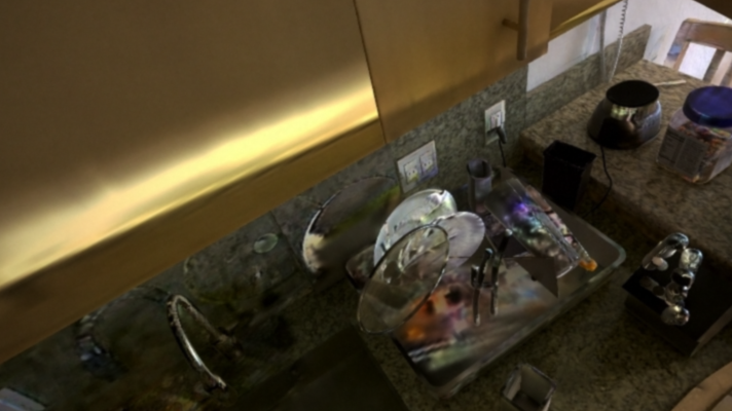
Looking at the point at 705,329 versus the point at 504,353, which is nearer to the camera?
the point at 705,329

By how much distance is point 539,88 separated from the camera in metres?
1.182

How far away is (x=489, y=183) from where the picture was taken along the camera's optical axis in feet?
3.559

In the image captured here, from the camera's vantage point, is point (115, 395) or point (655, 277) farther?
point (115, 395)

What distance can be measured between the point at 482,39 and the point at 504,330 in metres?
0.664

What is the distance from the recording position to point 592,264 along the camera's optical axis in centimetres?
95.6

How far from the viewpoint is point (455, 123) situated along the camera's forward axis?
1.078 metres

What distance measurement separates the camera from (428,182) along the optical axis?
1.153m

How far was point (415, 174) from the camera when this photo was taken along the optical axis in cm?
109.5

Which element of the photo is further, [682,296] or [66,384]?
[66,384]

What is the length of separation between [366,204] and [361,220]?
0.045 metres

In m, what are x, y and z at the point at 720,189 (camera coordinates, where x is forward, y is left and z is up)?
(0.985, -0.783, 0.035)

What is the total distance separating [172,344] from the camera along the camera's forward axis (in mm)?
1012

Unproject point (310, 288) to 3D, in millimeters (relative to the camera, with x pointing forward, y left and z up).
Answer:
(1155, 143, -216)

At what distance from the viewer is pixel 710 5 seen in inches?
25.02

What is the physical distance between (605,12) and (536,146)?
37.0 cm

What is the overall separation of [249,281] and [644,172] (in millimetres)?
966

